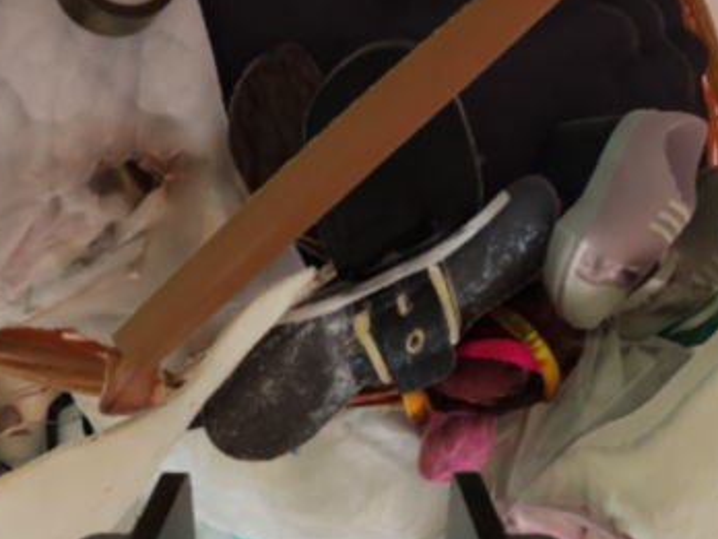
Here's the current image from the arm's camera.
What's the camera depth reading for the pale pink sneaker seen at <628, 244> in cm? 30.6
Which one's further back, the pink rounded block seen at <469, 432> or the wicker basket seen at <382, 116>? pink rounded block
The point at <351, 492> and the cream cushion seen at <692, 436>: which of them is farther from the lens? point at <351, 492>
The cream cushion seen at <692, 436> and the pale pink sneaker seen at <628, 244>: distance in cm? 11.0
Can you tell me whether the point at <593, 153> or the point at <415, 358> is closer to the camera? point at <415, 358>
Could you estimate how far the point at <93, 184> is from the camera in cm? 24.6
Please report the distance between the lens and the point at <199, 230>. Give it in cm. 27.4
